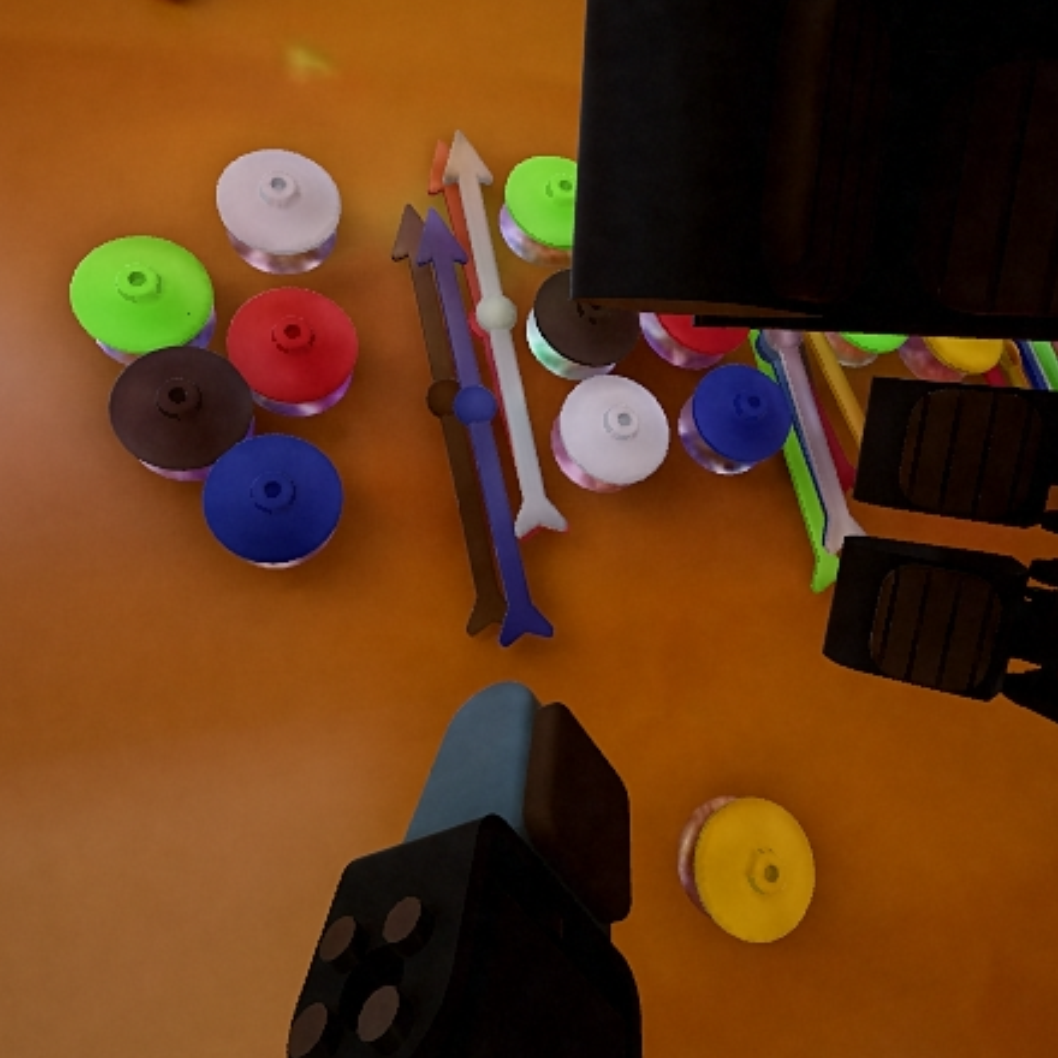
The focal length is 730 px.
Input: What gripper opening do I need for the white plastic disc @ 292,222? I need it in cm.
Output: 2.4 cm
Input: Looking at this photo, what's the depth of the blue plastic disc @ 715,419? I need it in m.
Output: 0.161 m
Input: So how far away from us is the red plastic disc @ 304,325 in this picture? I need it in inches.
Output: 5.5 in
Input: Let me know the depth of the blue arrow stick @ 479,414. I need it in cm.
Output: 15.3 cm
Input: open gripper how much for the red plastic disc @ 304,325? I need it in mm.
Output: 24 mm
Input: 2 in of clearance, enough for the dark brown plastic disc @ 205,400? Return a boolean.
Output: True
